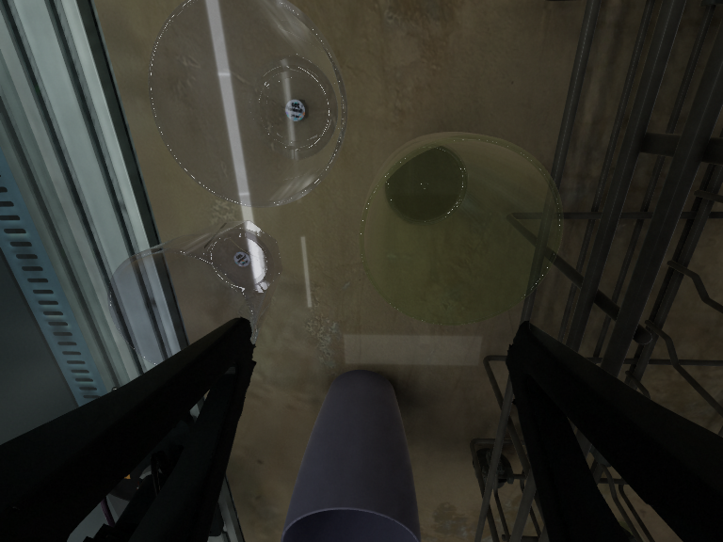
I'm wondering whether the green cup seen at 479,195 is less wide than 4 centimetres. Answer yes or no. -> No
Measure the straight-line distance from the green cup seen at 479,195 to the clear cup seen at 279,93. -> 13.9 centimetres
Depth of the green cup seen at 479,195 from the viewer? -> 21.2 centimetres
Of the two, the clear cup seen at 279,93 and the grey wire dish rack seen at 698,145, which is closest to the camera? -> The grey wire dish rack
